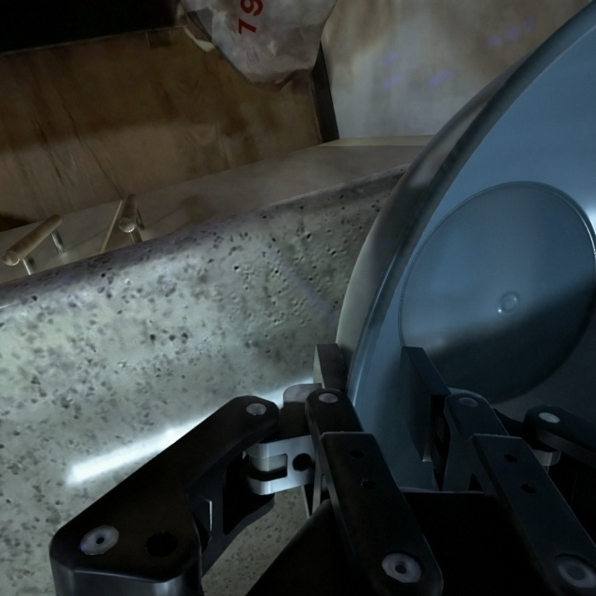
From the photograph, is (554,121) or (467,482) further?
(554,121)

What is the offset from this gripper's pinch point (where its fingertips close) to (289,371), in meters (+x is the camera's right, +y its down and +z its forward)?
(-0.029, 0.019, 0.125)

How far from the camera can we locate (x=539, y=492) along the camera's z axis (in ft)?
0.282

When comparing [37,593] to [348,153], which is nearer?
[37,593]

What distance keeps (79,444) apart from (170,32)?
3.137 ft

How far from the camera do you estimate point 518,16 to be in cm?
49.0

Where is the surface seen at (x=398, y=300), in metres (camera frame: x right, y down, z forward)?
(0.055, 0.001, 0.263)

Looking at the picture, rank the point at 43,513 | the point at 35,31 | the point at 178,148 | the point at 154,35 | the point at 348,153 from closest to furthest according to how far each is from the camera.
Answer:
the point at 43,513, the point at 348,153, the point at 35,31, the point at 154,35, the point at 178,148

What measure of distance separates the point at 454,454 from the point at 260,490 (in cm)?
4.8

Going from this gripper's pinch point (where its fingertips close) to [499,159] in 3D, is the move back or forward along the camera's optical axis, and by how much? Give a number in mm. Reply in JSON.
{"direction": "forward", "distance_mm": 74}

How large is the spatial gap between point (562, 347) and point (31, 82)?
1034mm

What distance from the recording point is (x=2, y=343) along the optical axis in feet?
0.798

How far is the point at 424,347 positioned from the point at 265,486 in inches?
7.13

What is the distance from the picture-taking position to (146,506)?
3.32 inches

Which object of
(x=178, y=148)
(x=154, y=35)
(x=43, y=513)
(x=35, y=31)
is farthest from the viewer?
(x=178, y=148)

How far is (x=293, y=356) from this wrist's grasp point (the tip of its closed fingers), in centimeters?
12.6

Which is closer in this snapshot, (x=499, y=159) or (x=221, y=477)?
(x=221, y=477)

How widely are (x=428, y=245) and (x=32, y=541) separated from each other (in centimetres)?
28.1

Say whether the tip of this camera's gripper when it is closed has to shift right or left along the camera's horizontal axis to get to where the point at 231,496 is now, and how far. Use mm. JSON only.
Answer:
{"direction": "left", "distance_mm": 41}

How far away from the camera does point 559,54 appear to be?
118mm

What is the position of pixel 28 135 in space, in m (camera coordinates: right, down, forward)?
(-0.536, -0.323, 0.962)

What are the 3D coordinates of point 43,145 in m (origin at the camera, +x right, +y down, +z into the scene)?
(-0.512, -0.307, 0.974)

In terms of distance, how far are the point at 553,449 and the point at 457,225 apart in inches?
6.49

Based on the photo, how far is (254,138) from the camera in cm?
109.1

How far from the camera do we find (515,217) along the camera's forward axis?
26.9 centimetres

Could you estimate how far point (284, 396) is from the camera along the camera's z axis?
0.134 metres

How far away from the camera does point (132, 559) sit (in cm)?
7.3
